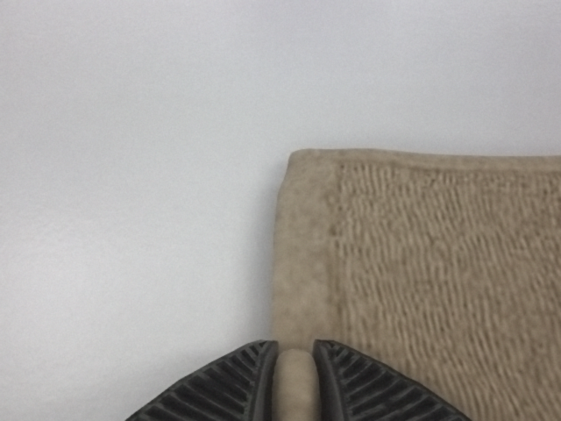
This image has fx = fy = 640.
(1) Depth check: is pixel <493, 139> in front of pixel <401, 412> from the camera's point of view? True or false?
Solution: False.
(2) Depth check: is pixel <39, 408> in front of pixel <202, 97> from the camera's point of view? True or false?
Solution: True.
(3) Depth check: is pixel <281, 65> in front of pixel <410, 189> from the camera's point of view? True or false?
Solution: False.
(4) What's the distance between pixel <202, 97> and pixel <401, 412>? (Unit: mm)
Solution: About 159 millimetres.
(5) Distance from pixel <493, 139> to pixel <410, 189>? (Unit: mm)
Solution: About 56 millimetres.
(6) What depth would a depth sensor at the camera report for pixel <84, 177>? (Unit: mm)
Solution: About 215 millimetres.
